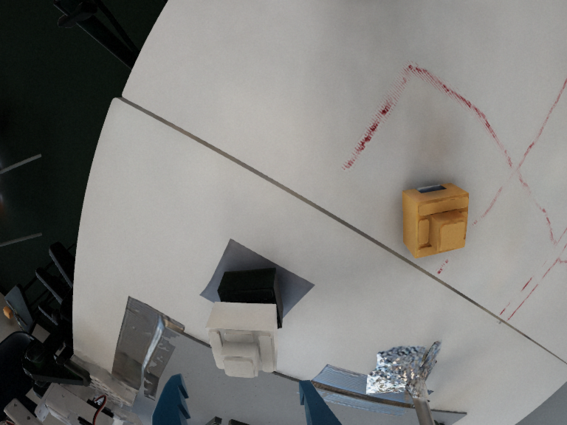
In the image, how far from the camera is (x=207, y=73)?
0.121 metres

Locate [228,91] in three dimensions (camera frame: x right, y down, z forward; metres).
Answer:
(-0.027, -0.060, 0.124)

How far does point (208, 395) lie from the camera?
21.7cm

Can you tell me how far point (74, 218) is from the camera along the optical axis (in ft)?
3.291

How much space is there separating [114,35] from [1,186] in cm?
169.9

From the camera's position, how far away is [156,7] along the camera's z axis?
69.1 centimetres

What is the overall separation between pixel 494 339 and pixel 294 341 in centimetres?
19.4

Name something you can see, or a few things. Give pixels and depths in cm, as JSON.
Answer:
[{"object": "white block", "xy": [240, 356], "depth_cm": 11.0}, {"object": "yellow-orange block", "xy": [444, 232], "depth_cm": 11.3}]

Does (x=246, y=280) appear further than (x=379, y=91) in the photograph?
Yes

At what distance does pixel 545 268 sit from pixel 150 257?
12.30 inches

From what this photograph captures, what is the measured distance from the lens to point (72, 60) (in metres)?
0.749

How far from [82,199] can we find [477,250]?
129.7 cm

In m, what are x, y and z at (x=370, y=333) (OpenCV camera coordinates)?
(0.064, 0.088, 0.179)

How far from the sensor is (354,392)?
210 millimetres

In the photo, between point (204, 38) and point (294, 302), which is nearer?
point (204, 38)

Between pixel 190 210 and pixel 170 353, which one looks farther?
pixel 170 353

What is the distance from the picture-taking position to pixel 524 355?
20.2 cm

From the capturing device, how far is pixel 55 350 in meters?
0.206
